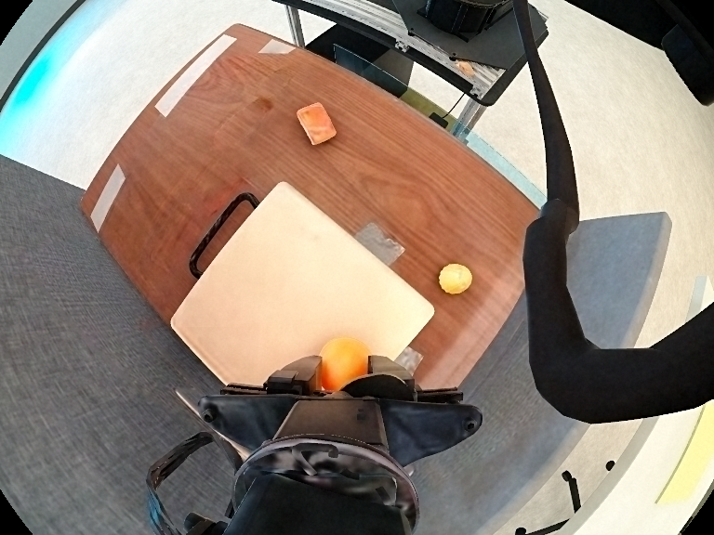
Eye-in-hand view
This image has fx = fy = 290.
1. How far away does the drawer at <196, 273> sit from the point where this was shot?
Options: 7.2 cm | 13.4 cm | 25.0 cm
25.0 cm
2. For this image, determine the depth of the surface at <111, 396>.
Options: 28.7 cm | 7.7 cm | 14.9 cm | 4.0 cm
14.9 cm
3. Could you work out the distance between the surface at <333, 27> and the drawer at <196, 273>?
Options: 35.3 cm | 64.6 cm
64.6 cm
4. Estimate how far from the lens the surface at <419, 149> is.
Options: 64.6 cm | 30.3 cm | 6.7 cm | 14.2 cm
30.3 cm
